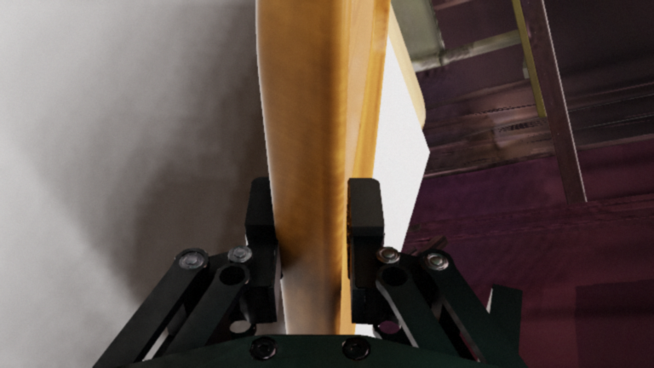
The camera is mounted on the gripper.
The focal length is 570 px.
[INFO] shallower of pixel (548, 214) and pixel (369, 65): pixel (369, 65)
[INFO] nearer item, pixel (505, 190) vs pixel (400, 160): pixel (400, 160)
[INFO] depth excess of pixel (600, 207) over pixel (160, 161) (centimeters): 108
[INFO] depth at pixel (549, 280) (centimeters): 169
